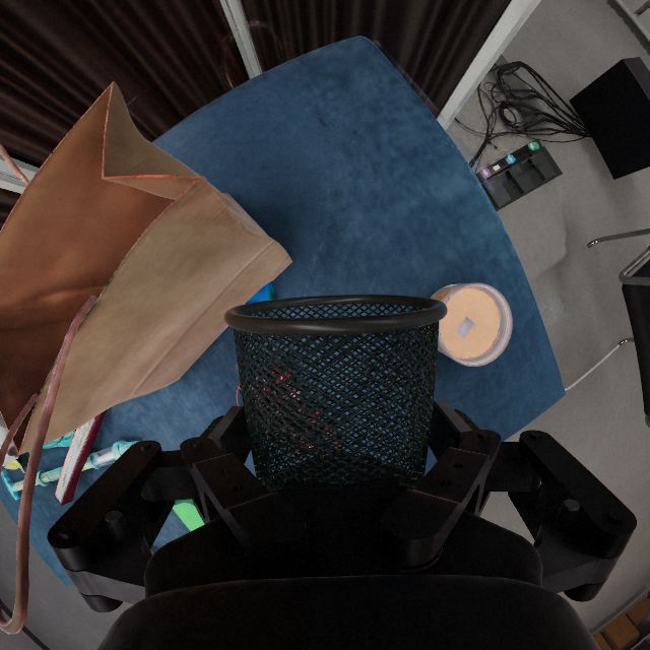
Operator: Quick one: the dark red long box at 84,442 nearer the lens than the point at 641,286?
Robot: yes
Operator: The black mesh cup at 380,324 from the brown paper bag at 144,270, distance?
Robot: 11.1 centimetres
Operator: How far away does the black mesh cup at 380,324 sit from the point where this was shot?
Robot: 8.9 centimetres
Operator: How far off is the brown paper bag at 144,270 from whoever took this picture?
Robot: 13.4 centimetres
